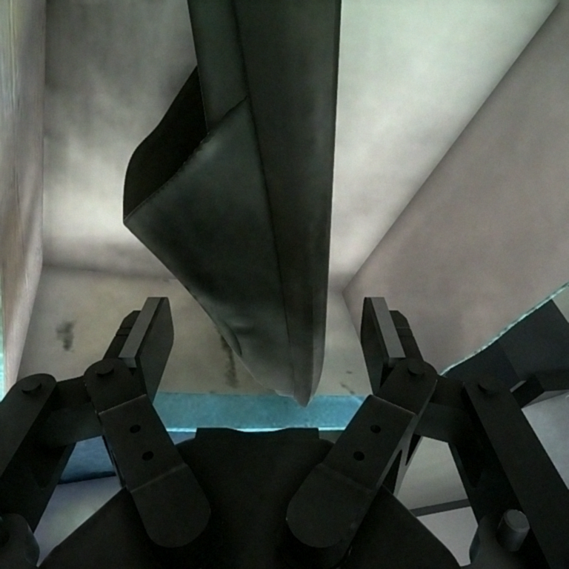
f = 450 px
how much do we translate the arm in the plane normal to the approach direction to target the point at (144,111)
Left by 53 mm, then up by 65 mm
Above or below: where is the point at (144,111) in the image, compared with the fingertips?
Above
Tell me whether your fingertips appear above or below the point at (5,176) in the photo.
Below
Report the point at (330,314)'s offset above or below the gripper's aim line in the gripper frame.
Down by 74 mm
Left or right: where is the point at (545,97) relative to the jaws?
Right
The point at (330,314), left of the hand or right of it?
Right
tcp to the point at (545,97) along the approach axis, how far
60 mm
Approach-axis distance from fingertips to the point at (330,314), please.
105 mm
